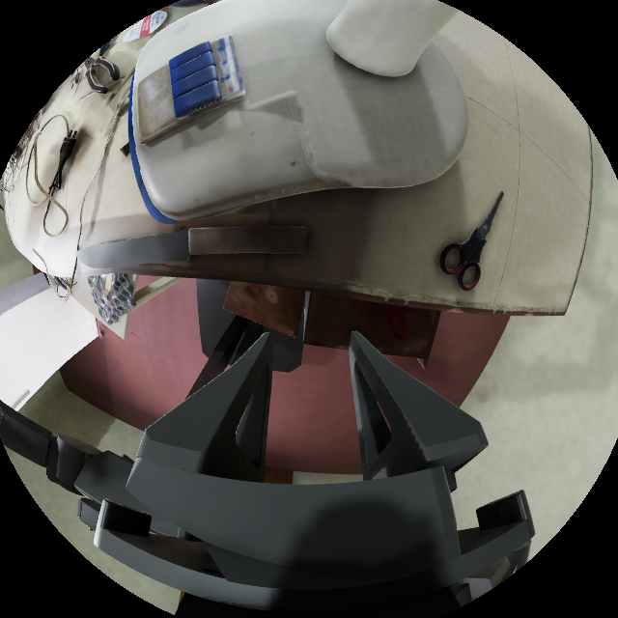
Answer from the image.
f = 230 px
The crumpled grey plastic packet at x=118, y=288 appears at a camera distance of fifty-two centimetres.
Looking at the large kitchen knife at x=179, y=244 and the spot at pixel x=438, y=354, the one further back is the spot at pixel x=438, y=354.
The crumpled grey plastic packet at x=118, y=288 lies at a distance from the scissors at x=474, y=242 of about eighty-two centimetres.
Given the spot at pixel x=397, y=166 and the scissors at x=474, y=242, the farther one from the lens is the scissors at x=474, y=242.
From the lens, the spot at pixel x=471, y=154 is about seventeen centimetres away.
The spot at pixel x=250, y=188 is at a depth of fifteen centimetres.
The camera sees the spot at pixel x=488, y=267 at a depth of twenty-three centimetres.
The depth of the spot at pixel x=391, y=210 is twenty-one centimetres.
